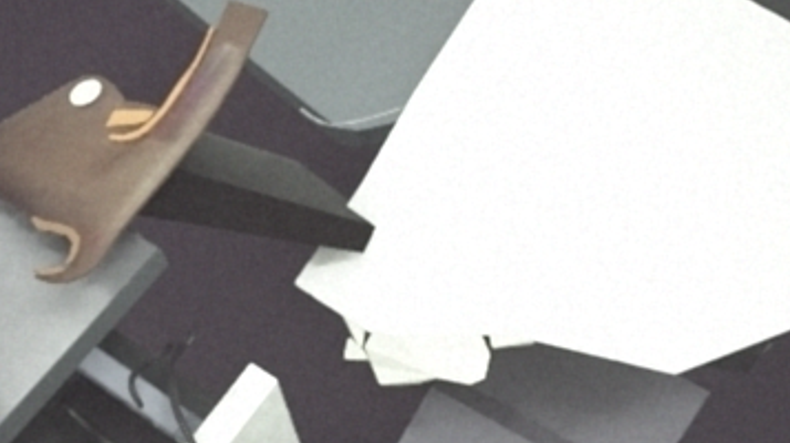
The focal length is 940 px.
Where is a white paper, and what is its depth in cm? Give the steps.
Position in the image: (441, 351)
Opposite edges: (347, 348), (486, 367)
Size in pixels = √((486 - 347)² + (367 - 348)²) = 140 px
Actual size ≈ 8.2 cm
Depth = focal length × actual size / size in pixels = 940 × 8.2 / 140 = 55.1 cm
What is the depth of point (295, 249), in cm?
134.8
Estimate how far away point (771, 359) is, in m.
1.221
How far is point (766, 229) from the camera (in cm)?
55.4
